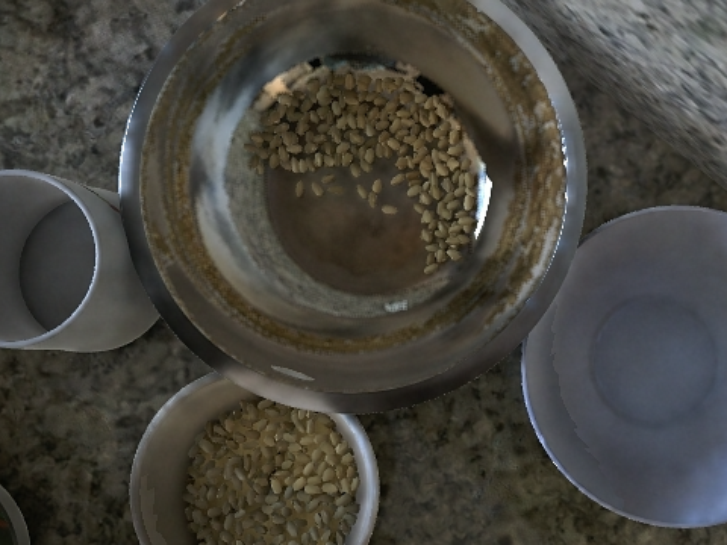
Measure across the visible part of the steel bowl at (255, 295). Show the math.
True size ≈ 24.3 cm
Opposite edges: (120, 207), (586, 207)
Size in the image = 586 - 120 = 466 px
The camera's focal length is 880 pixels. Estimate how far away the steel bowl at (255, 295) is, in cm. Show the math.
Depth = focal length × true size / size in the image = 880 × 24.3 / 466 = 45.9 cm
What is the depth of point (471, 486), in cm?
52.1
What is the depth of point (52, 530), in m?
0.52
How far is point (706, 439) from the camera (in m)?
0.51
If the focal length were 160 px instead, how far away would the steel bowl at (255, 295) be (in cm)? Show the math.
Depth = focal length × true size / size in the image = 160 × 24.3 / 466 = 8.3 cm
